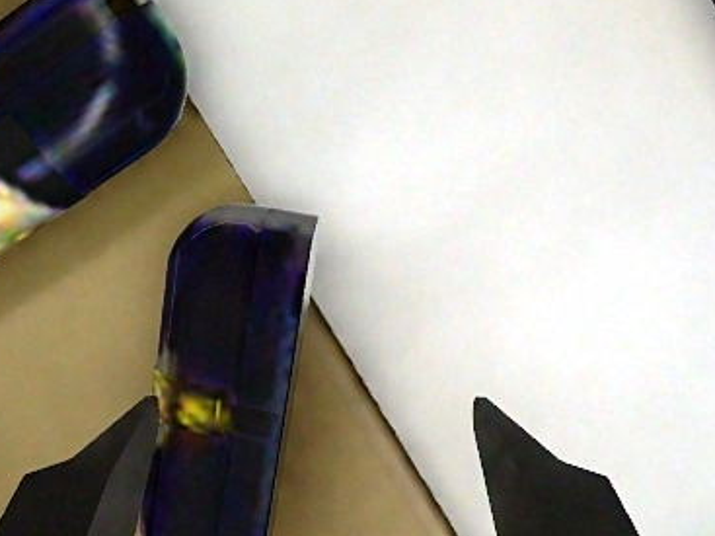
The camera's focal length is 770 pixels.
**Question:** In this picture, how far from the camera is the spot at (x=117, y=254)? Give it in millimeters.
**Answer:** 183 millimeters.

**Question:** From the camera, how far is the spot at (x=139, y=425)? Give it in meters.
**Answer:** 0.127 meters.

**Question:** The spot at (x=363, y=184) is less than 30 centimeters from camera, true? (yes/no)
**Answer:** Yes.

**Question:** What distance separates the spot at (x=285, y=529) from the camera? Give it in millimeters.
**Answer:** 203 millimeters.

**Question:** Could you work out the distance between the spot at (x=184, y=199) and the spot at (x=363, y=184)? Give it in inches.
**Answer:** 1.7 inches.

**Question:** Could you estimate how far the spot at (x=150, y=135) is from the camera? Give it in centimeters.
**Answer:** 16.7 centimeters.

